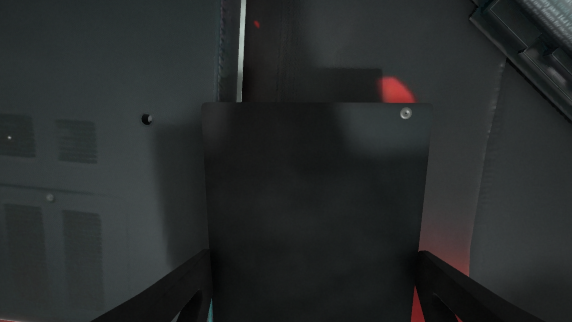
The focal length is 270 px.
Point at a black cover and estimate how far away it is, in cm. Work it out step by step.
Position in the image: (315, 282)
Edges: (208, 226), (420, 226)
Apparent size = 420 - 208 = 212 px
Actual size ~ 7.8 cm
Distance = focal length * actual size / apparent size = 270 * 7.8 / 212 = 9.9 cm
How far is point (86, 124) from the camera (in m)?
0.130
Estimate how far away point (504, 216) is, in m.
0.148
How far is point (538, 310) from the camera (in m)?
0.156
